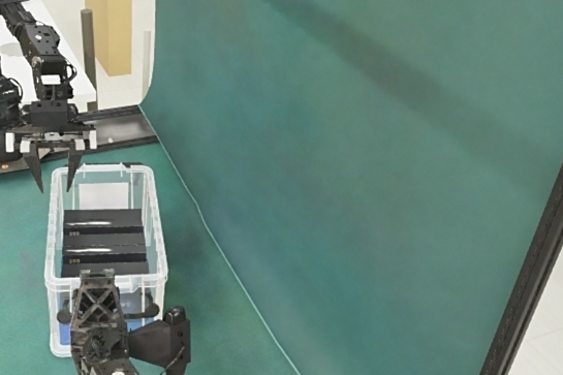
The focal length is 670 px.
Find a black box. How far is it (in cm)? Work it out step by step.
Location: (81, 242)
Endpoints: (63, 241), (145, 238)
Apparent size = sqrt((145 - 63)^2 + (241 - 238)^2) = 82 px
Actual size ≈ 14.2 cm
Depth = focal length * actual size / apparent size = 670 * 14.2 / 82 = 116.0 cm
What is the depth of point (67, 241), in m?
1.151
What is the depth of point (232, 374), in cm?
106.3
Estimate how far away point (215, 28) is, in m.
1.329
